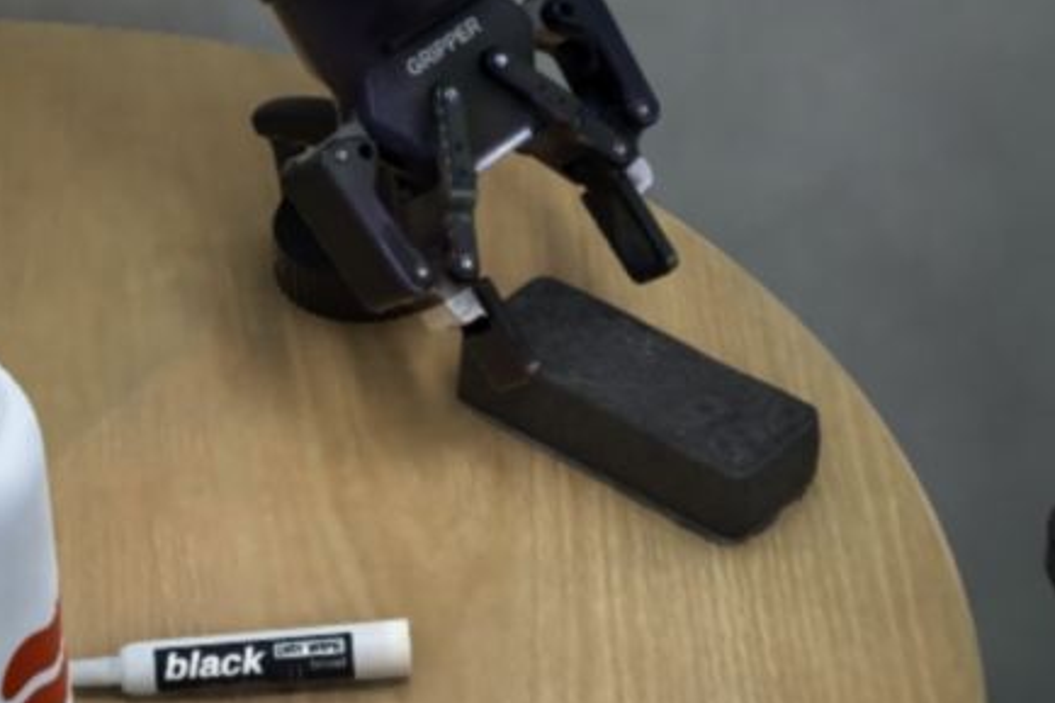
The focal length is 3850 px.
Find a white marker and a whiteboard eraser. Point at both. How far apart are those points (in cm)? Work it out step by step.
White marker: at (302, 657), depth ~ 122.5 cm
Whiteboard eraser: at (715, 475), depth ~ 127.3 cm
Gap across the image ~ 14.5 cm
Depth gap = 127.3 - 122.5 = 4.8 cm
Distance = sqrt(gap across the image**2 + depth gap**2) = sqrt(14.5**2 + 4.8**2) = 15.3 cm
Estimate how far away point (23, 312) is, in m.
1.39
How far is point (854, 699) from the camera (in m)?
1.23
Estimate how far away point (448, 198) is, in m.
1.27
